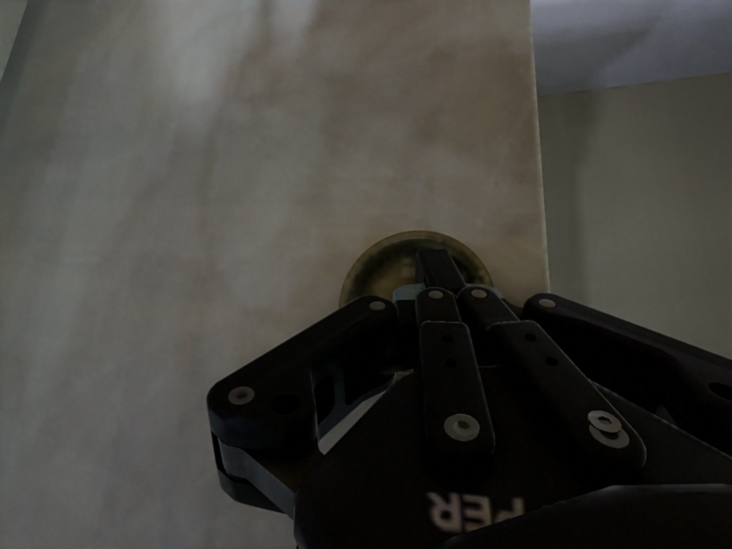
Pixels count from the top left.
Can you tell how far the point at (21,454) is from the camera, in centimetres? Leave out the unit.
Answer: 19.5
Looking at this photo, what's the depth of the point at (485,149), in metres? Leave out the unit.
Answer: 0.180
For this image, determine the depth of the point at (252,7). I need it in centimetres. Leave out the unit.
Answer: 23.8
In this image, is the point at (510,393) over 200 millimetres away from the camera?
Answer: Nope
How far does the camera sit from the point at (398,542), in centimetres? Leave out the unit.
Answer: 6.2
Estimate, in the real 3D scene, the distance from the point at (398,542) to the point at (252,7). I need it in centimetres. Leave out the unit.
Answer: 26.5
